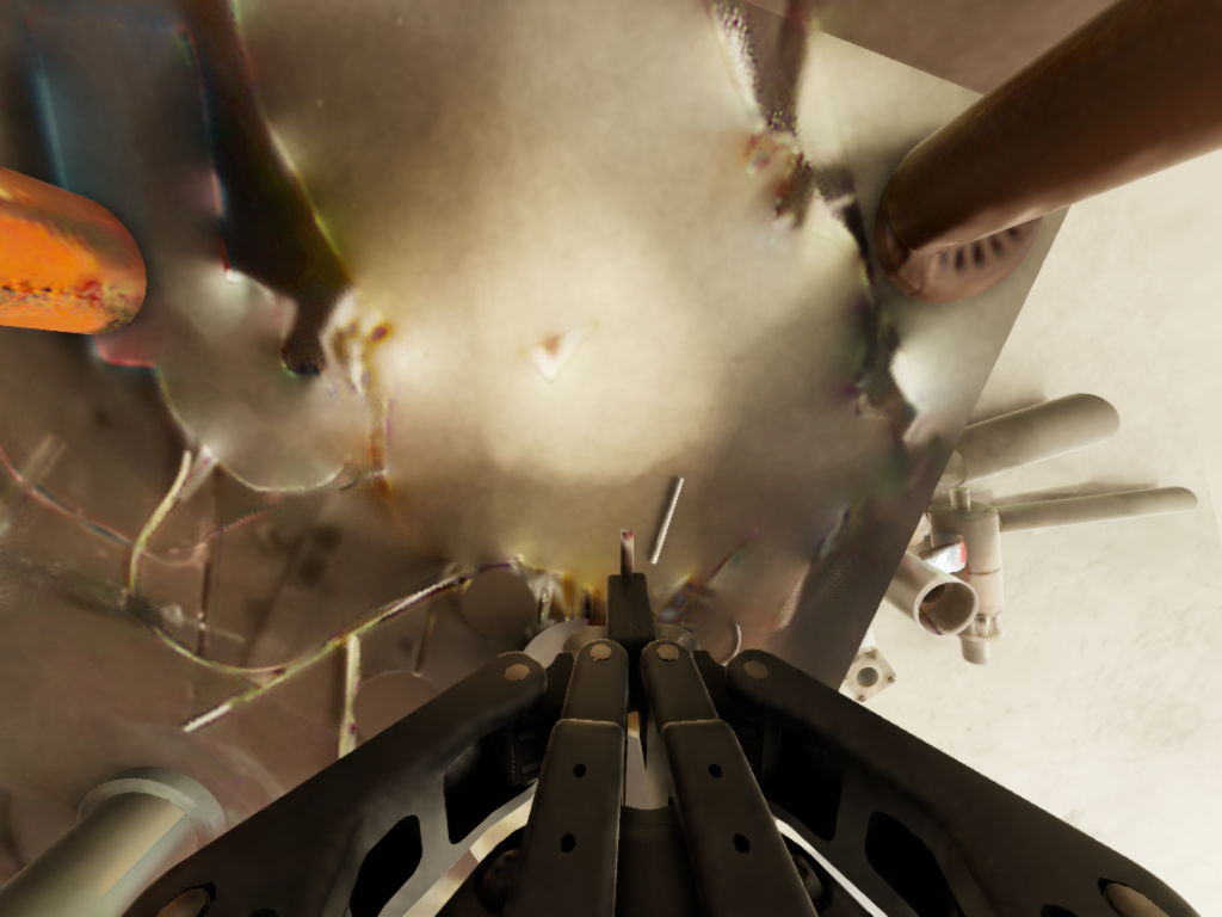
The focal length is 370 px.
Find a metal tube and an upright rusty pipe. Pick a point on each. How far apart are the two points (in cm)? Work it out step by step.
Metal tube: at (937, 610), depth ≈ 86.1 cm
Upright rusty pipe: at (997, 151), depth ≈ 13.7 cm
Difference across the image ≈ 78.4 cm
Depth difference = 86.1 − 13.7 = 72.4 cm
Total distance = √(difference across the image² + depth difference²) = √(78.4² + 72.4²) = 106.7 cm
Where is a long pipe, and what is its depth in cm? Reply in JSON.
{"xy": [1137, 502], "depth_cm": 92.4}
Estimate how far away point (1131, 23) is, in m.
0.10
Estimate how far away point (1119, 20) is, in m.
0.10
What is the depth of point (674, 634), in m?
0.10
